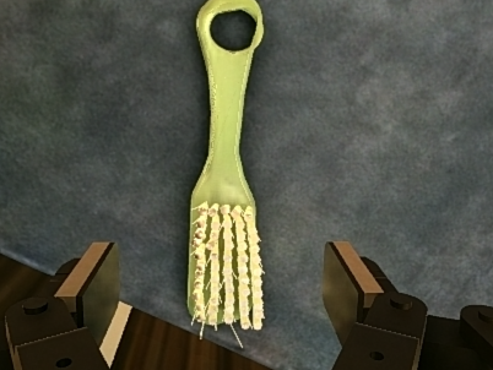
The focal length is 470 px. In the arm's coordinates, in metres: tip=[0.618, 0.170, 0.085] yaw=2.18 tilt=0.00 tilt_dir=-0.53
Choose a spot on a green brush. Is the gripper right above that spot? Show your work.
Green brush: pixel (233, 229)
Going straight down, the gripper lands at: (223, 211)
Offset right in the picture: about 0.005 m
Offset up in the picture: about -0.013 m
Picture right, in the arm's axes = (cos(yaw), sin(yaw)) = (cos(2.18), sin(2.18)) = (-0.572, 0.820)
Picture up, in the arm's axes = (-sin(yaw), cos(yaw)) = (-0.820, -0.572)
Move = offset right * picture right + offset up * picture up = 0.005 * (-0.572, 0.820) + (-0.013) * (-0.820, -0.572) = (0.008, 0.012) m
Target = tip + move = (0.618, 0.170) + (0.008, 0.012) = (0.626, 0.182) m
Length of the move = sqrt(0.008^2 + 0.012^2) = 0.014 m
Lined up (within 0.02 m)? 0.014 < 0.02, so yes
